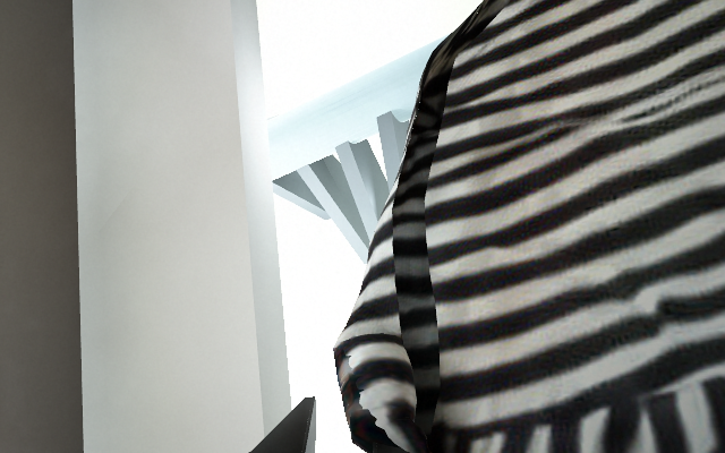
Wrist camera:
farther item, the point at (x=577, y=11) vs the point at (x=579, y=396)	point at (x=577, y=11)
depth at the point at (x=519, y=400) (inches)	4.3
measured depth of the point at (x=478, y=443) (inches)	4.3
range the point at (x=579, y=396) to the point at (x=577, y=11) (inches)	2.5
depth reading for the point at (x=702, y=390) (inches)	3.7
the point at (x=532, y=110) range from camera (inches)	5.0
